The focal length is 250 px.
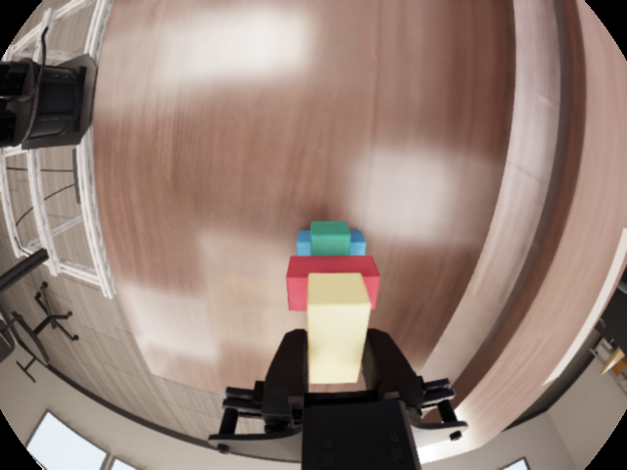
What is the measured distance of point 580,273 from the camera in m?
0.109

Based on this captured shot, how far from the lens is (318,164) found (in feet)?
0.695

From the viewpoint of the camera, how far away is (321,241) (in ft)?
0.579

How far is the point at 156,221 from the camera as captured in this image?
0.234 m

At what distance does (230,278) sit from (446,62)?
0.314 metres

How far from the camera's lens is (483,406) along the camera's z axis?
0.172 metres

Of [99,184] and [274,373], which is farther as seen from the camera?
[99,184]

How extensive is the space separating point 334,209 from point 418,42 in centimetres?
18.2

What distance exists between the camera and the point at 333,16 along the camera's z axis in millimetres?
157

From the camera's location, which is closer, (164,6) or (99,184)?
(164,6)

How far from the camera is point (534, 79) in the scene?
5.87 inches

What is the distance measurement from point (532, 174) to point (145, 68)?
41.4cm

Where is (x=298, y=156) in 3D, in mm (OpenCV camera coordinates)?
(-13, -69, 209)

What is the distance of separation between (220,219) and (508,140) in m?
0.315

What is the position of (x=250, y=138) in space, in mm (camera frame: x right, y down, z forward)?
(-56, -85, 203)

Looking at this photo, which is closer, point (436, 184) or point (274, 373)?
point (274, 373)

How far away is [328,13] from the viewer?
0.156 metres
